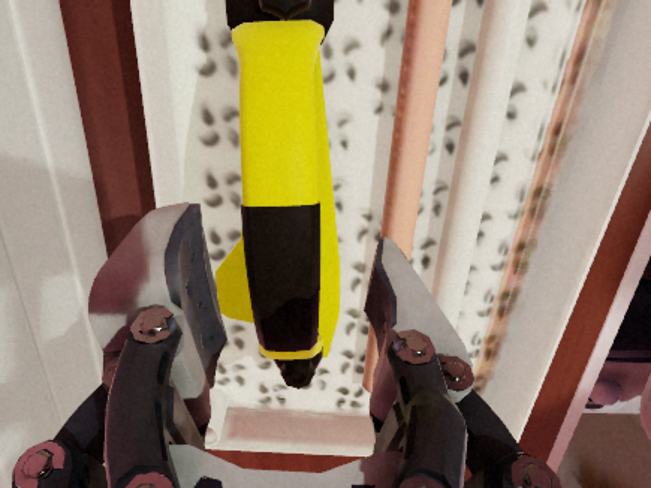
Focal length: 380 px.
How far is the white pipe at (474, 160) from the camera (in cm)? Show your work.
Physical size ≈ 1.5 cm
Edge pixels: (456, 156), (493, 164)
Apparent size = sqrt((493 - 456)^2 + (164 - 156)^2) = 38 px
Depth = focal length * physical size / apparent size = 380 * 1.5 / 38 = 15.0 cm
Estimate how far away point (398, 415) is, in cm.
7.5
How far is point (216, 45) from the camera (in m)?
0.15
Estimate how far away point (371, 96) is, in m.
0.16
